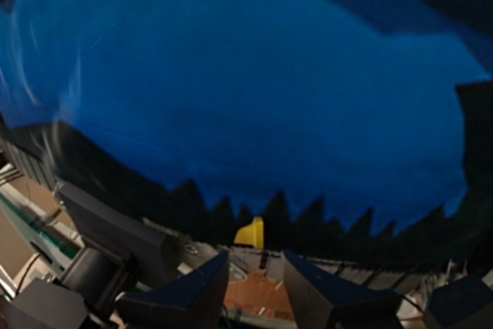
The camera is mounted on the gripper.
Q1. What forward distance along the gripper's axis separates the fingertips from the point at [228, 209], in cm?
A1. 5.1 cm

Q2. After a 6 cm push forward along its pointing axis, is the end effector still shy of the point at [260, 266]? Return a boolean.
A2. true

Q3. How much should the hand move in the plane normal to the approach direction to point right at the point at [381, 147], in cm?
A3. right: 7.7 cm, then up: 6.5 cm

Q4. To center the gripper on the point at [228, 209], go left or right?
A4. left

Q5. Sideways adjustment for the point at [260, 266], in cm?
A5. right: 0.9 cm

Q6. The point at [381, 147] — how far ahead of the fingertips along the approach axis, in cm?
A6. 1.0 cm

